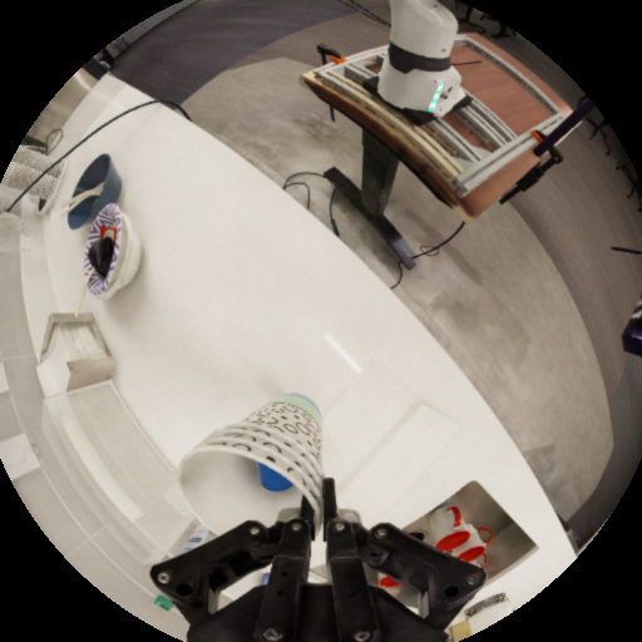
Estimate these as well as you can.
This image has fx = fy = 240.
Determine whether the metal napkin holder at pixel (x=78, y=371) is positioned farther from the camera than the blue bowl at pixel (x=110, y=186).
no
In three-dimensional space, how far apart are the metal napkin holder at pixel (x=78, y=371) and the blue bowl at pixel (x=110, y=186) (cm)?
Around 34.6cm, point to point.
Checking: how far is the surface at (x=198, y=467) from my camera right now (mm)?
Its depth is about 123mm.
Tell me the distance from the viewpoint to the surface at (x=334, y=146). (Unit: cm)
Maybe 112.7cm.
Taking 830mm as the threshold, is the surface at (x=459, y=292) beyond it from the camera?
yes
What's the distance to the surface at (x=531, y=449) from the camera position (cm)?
102.6cm, roughly.
